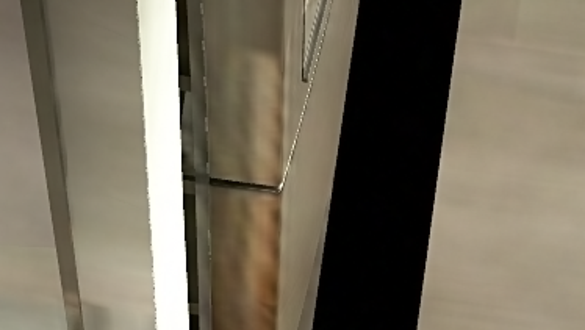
Which would the camera see as farther away: the spot at pixel (496, 27) or the spot at pixel (143, 89)?

the spot at pixel (496, 27)

Of the spot at pixel (474, 258) and the spot at pixel (135, 296), which sits deeper in the scene?

the spot at pixel (474, 258)

What is the true 3D distance from the spot at pixel (474, 258) to the spot at pixel (135, 296)? No need to be exact.

1.4 metres

Is the separation between the spot at pixel (251, 177) and the camera under 2 metres?

no

